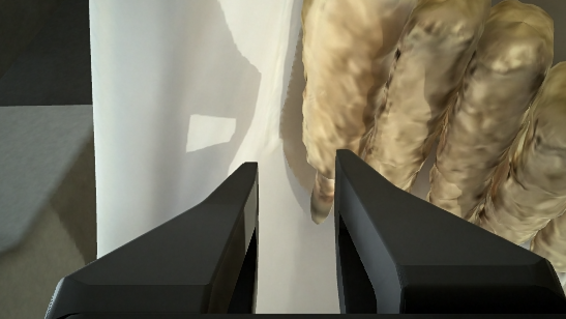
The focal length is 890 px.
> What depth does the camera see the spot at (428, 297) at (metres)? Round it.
I'd estimate 0.10 metres.
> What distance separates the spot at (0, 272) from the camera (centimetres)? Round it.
The depth is 43 centimetres.
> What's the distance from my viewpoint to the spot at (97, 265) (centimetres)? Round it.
It's 11 centimetres away.
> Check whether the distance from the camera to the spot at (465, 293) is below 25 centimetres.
yes
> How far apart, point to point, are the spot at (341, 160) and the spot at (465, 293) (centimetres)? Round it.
Straight line: 7 centimetres.
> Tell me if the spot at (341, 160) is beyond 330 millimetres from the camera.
no
